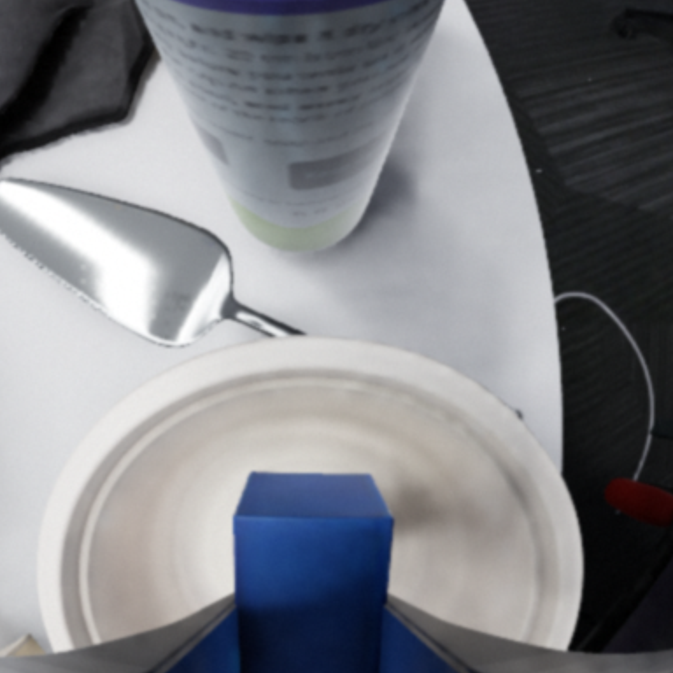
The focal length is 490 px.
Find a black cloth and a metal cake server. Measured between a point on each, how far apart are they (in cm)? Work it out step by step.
Black cloth: at (4, 14), depth ~ 15.1 cm
Metal cake server: at (144, 281), depth ~ 17.2 cm
Difference across the image ~ 13.6 cm
Depth difference = 17.2 - 15.1 = 2.1 cm
Total distance = sqrt(difference across the image**2 + depth difference**2) = sqrt(13.6**2 + 2.1**2) = 13.8 cm
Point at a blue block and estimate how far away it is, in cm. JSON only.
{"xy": [304, 572], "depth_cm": 8.1}
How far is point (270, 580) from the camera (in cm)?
8.1
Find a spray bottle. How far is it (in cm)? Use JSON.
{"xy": [314, 67], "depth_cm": 5.9}
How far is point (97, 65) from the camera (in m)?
0.18
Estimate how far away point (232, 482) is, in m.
0.17
